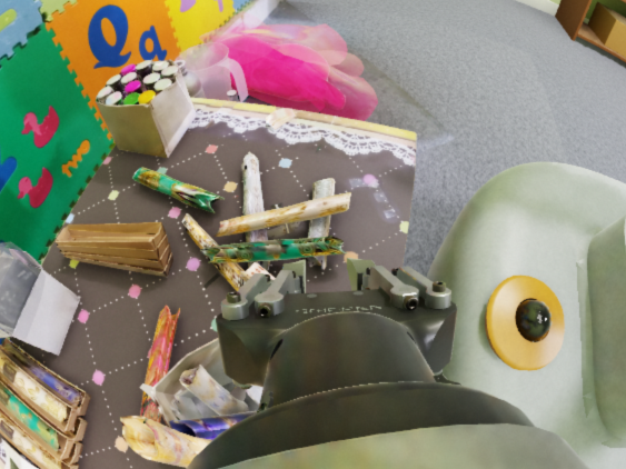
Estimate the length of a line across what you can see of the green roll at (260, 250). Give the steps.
True span ≈ 12.5 cm
Edge pixels: (205, 255), (341, 245)
Span in the image = √((341 - 205)² + (255 - 245)²) = 136 px
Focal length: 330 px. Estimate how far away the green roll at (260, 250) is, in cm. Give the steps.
Distance from the camera = focal length · true span / span in the image = 330 · 12.5 / 136 = 30.3 cm
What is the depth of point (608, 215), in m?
0.307
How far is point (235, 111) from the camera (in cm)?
42.7
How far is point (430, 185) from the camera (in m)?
0.664
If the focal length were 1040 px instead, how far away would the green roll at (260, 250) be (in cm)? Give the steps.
Distance from the camera = focal length · true span / span in the image = 1040 · 12.5 / 136 = 95.6 cm
